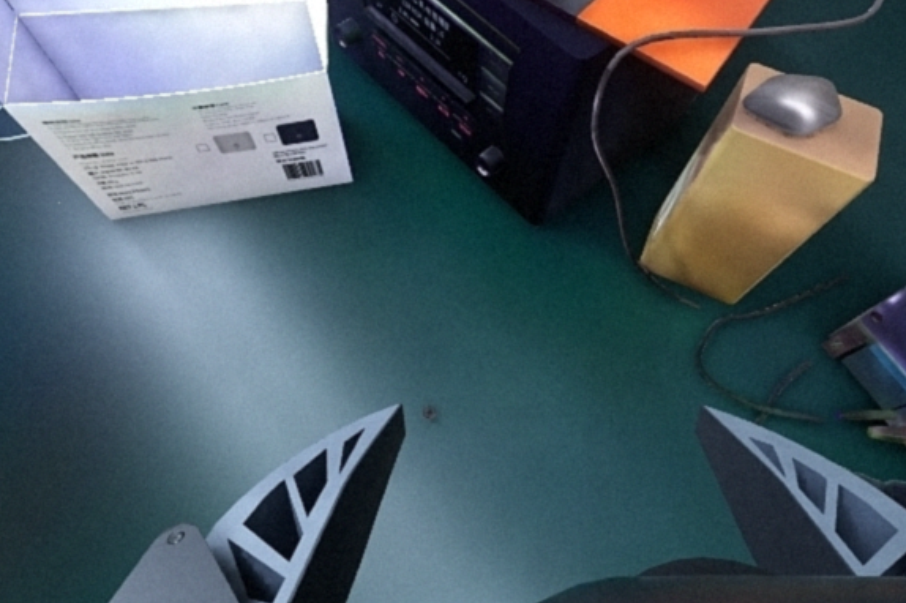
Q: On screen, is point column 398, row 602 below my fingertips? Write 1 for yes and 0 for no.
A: 1.
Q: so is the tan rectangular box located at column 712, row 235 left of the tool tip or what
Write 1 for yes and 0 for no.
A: 0
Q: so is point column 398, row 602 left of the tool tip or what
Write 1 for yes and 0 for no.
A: 1
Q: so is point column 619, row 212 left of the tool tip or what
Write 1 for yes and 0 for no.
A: 0
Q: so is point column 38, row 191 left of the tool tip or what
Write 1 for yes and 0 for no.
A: 1
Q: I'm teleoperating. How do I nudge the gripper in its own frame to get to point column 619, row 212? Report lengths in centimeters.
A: You'd move 5.9 cm right, 1.3 cm up and 20.3 cm forward.
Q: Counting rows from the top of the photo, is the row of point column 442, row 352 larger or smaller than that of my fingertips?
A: The row number is smaller for point column 442, row 352.
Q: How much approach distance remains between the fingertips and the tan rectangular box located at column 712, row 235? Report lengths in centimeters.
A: 20.8 cm more.
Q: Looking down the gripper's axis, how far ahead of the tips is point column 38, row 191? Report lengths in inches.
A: 9.9 in in the pointing direction.
